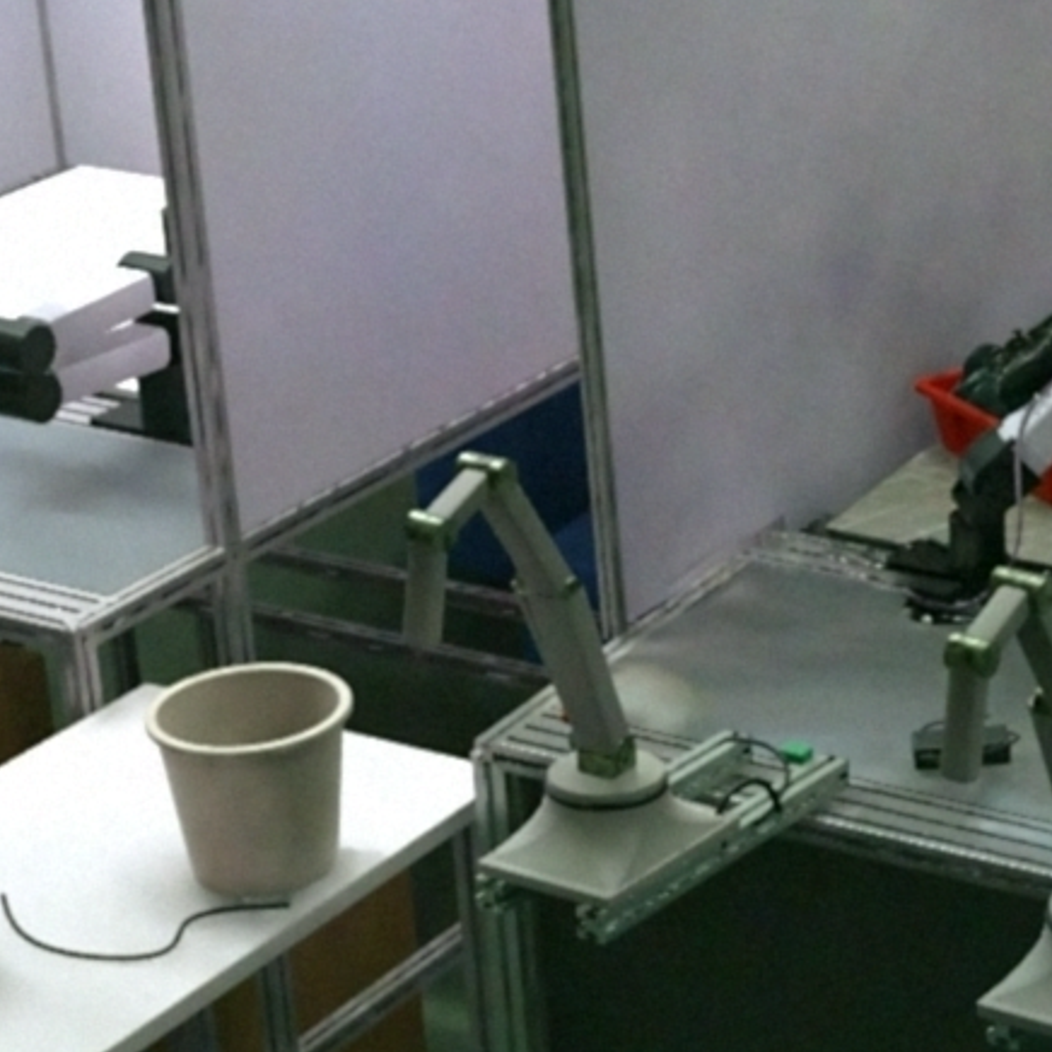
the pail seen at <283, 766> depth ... 353 cm
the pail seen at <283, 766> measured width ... 17 cm
